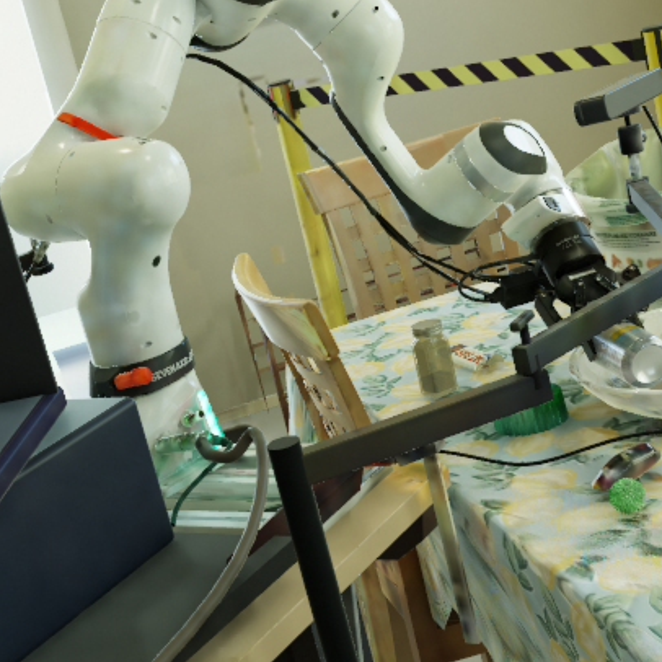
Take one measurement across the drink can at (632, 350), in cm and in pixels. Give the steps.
Real size ≈ 6.6 cm
Edge pixels: (618, 376), (645, 329)
Size in the image = √((645 − 618)² + (376 − 329)²) = 54 px
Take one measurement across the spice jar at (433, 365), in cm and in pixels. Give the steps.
Real size ≈ 8.7 cm
Edge pixels: (428, 337), (440, 397)
Size in the image = √((440 − 428)² + (397 − 337)²) = 61 px
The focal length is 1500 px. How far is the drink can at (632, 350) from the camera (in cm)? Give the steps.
Depth = focal length × real size / size in the image = 1500 × 6.6 / 54 = 183.3 cm
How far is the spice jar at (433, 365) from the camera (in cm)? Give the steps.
Depth = focal length × real size / size in the image = 1500 × 8.7 / 61 = 213.9 cm
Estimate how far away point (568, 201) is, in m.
1.902
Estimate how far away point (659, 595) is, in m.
1.408
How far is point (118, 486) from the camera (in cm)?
148.7
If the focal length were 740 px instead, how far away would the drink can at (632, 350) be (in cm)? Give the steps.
Depth = focal length × real size / size in the image = 740 × 6.6 / 54 = 90.4 cm
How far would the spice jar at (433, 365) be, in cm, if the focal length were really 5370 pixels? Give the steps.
Depth = focal length × real size / size in the image = 5370 × 8.7 / 61 = 765.9 cm
